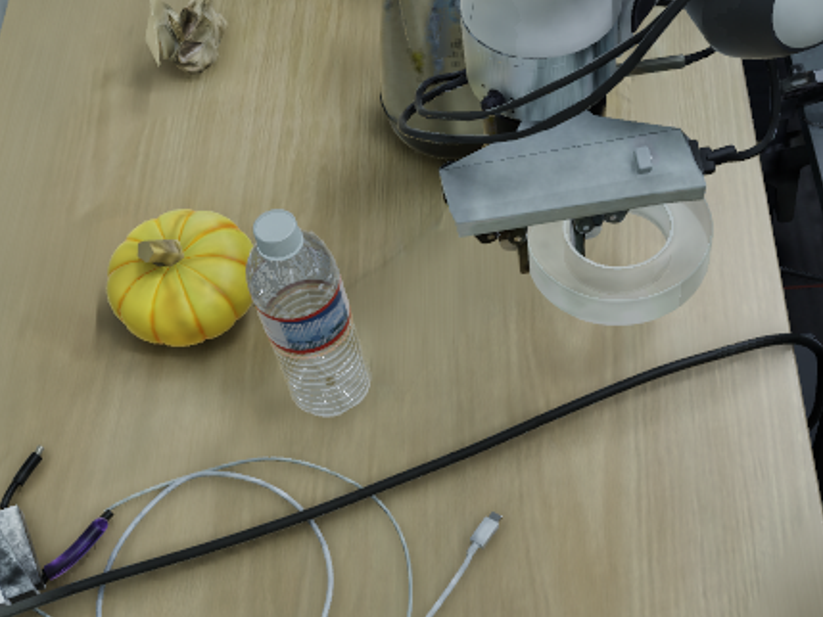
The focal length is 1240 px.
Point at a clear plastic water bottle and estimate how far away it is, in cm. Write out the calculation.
Pixel: (334, 361)
Edges: (268, 338), (350, 311)
Size in pixels = √((350 − 268)² + (338 − 311)²) = 86 px
Actual size ≈ 6.0 cm
Distance = focal length × actual size ÷ size in pixels = 1240 × 6.0 ÷ 86 = 86.5 cm
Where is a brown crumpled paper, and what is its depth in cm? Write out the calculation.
Pixel: (200, 20)
Edges: (186, 6), (186, 72)
Size in pixels = 72 − 6 = 66 px
Actual size ≈ 5.9 cm
Distance = focal length × actual size ÷ size in pixels = 1240 × 5.9 ÷ 66 = 110.8 cm
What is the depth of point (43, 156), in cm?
112.1
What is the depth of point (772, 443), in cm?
88.5
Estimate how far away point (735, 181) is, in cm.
101.6
